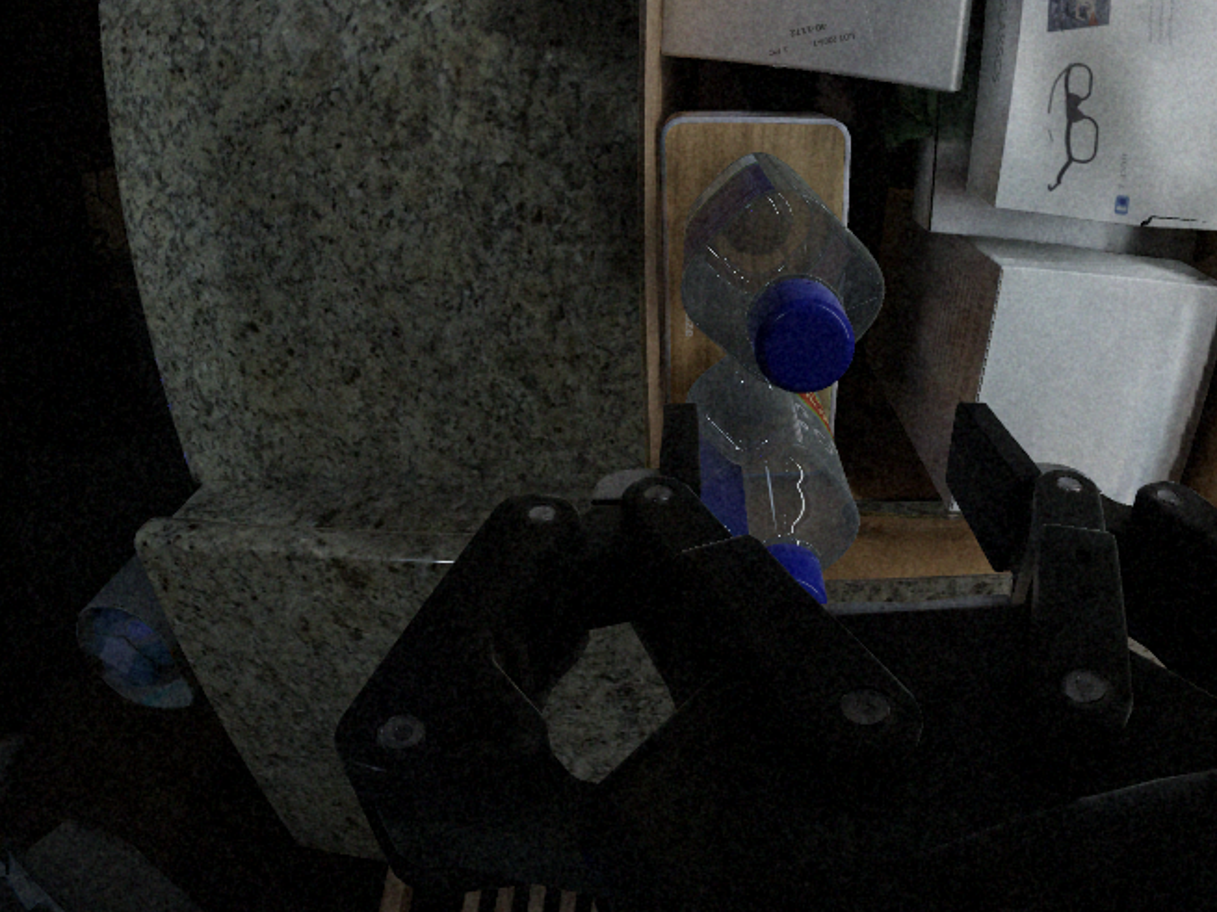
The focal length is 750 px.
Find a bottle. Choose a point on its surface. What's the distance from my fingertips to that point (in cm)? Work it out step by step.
Where the fingertips would meet: pixel (822, 432), depth ~ 17.0 cm
Bottle: pixel (734, 231), depth ~ 25.1 cm
Forward = object depth - fingertip depth = 25.1 - 17.0 = 8.1 cm
Right of the fingertips ~ -1.5 cm
Down from the fingertips ~ -6.3 cm
Straight-line distance = sqrt(forward**2 + right**2 + down**2) = sqrt(8.1**2 + (-1.5)**2 + (-6.3)**2) = 10.4 cm
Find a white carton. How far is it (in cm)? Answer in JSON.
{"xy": [1110, 8], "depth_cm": 27.6}
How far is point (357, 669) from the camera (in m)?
0.594
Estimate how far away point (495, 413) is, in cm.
61.7
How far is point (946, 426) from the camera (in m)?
0.399
